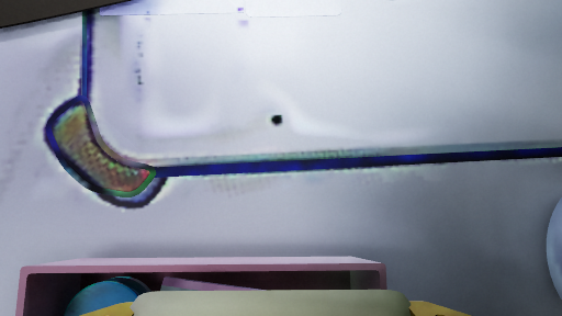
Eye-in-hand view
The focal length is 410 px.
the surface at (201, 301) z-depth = 3.2 in
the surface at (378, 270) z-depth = 4.3 in
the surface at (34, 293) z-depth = 4.2 in
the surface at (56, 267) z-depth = 4.1 in
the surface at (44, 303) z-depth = 4.4 in
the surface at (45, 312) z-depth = 4.5 in
